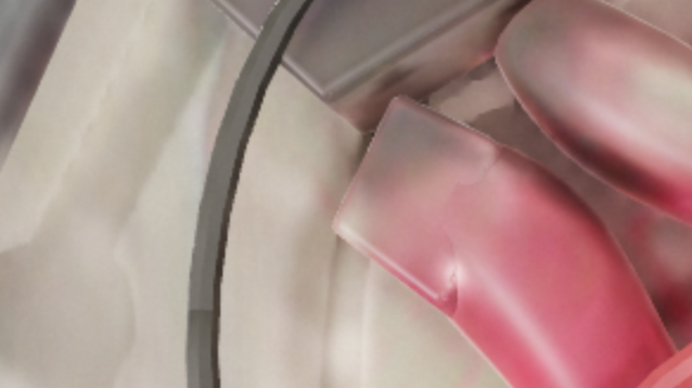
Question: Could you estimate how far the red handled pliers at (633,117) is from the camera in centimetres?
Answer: 29.8

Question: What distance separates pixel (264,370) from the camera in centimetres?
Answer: 32.3

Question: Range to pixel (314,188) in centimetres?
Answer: 32.7

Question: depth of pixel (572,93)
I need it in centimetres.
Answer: 30.2

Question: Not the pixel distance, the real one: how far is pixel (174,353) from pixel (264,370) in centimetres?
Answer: 1.1

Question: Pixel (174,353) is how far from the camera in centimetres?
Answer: 32.7

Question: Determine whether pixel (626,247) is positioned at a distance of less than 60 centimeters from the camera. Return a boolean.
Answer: true

